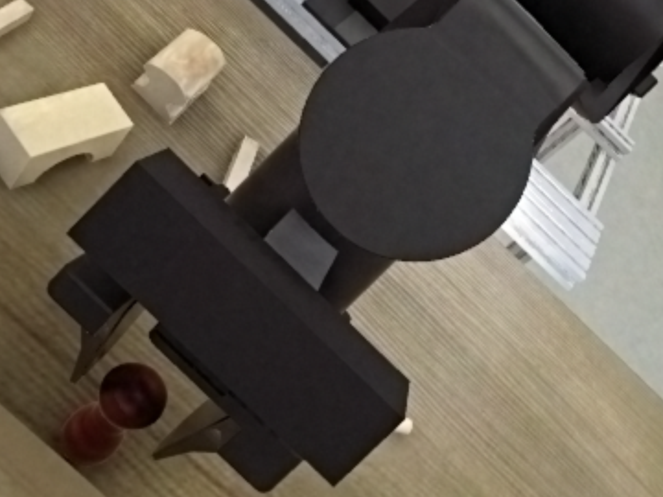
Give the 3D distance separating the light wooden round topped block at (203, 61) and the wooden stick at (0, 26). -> 10.8 centimetres.
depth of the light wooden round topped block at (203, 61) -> 54.0 centimetres.
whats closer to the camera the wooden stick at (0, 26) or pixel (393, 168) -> Pixel (393, 168).
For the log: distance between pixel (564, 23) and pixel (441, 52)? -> 8.3 centimetres.
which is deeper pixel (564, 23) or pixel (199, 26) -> Pixel (199, 26).
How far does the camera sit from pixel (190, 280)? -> 22.8 centimetres.
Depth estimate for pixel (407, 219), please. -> 22.3 centimetres.
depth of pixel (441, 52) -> 21.2 centimetres.
